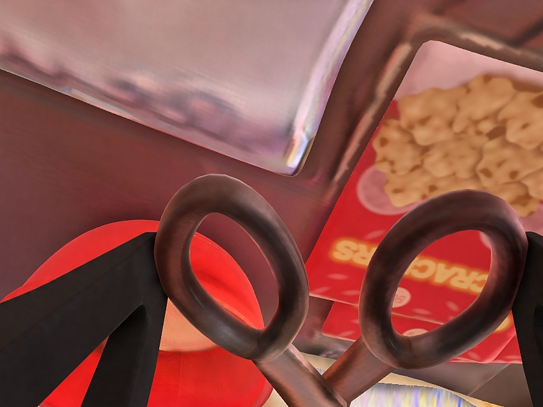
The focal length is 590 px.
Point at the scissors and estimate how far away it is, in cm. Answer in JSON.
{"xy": [394, 349], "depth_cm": 12.7}
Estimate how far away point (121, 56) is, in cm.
17.7
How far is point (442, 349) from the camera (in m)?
0.13
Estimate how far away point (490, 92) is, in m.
0.19
